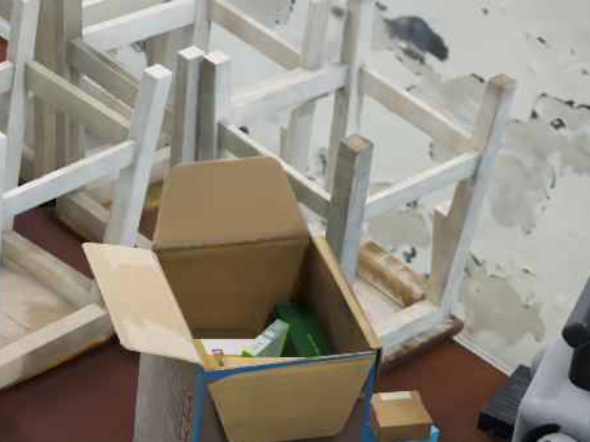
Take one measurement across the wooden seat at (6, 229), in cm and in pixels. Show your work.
Actual size ≈ 62.7 cm
Endpoints: (3, 389), (12, 10)
Size in the image = √((12 - 3)² + (389 - 10)²) = 379 px
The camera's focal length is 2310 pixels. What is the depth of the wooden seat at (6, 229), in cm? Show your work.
Depth = focal length · actual size / size in the image = 2310 · 62.7 / 379 = 382.2 cm
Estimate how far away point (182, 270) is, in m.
3.403
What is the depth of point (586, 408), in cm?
304.0
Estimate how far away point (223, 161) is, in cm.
338.8
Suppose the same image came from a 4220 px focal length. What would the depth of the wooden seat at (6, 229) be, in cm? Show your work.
Depth = focal length · actual size / size in the image = 4220 · 62.7 / 379 = 698.1 cm
